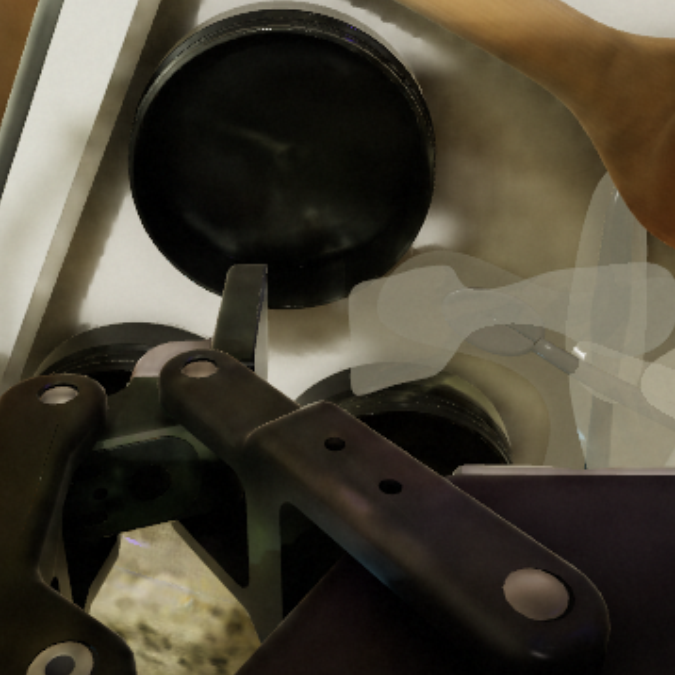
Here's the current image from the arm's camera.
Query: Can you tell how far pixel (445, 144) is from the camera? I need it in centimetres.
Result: It's about 26.0 cm away.
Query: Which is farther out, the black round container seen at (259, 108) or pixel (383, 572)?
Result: It's the black round container seen at (259, 108).
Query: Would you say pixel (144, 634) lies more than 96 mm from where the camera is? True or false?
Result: True
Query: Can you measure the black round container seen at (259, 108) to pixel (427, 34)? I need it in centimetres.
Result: It's about 5.7 cm.
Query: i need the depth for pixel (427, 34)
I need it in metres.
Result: I'd estimate 0.239 m.
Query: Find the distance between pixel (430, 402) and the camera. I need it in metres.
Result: Pixel (430, 402) sits about 0.293 m away.
